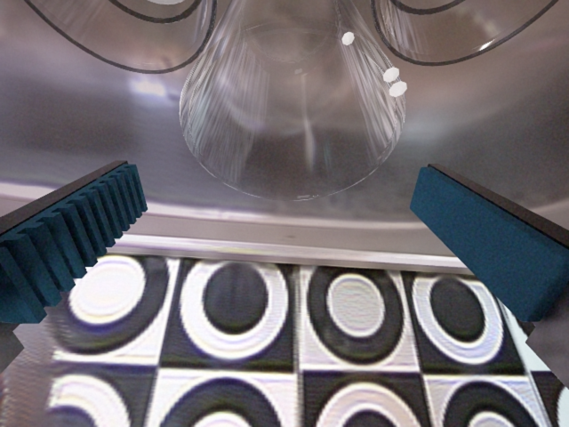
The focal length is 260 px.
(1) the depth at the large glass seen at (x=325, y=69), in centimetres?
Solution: approx. 13.4 centimetres
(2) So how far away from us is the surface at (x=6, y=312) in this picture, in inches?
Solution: approx. 1.8 inches
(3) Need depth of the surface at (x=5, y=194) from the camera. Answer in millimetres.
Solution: approx. 147 millimetres
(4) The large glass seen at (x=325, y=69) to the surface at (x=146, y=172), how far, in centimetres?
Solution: approx. 12.4 centimetres
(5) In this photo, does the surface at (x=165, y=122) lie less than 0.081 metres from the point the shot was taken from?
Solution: no
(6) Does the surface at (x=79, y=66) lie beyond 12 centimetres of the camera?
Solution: yes
